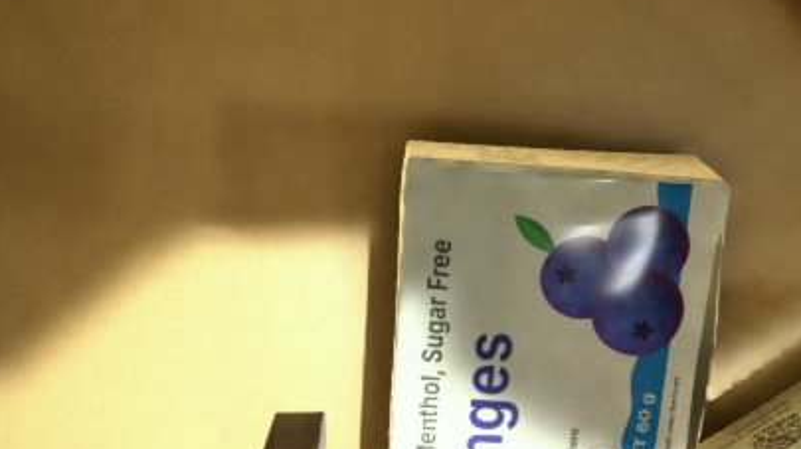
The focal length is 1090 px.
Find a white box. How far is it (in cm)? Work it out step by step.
Location: (586, 289)
Edge pixels: (389, 408), (701, 425)
Size in the image = √((701 - 389)² + (425 - 408)²) = 312 px
Real size ≈ 6.8 cm
Depth = focal length · real size / size in the image = 1090 · 6.8 / 312 = 23.8 cm
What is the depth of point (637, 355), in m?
0.224
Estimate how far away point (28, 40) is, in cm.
23.2
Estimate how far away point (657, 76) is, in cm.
23.6
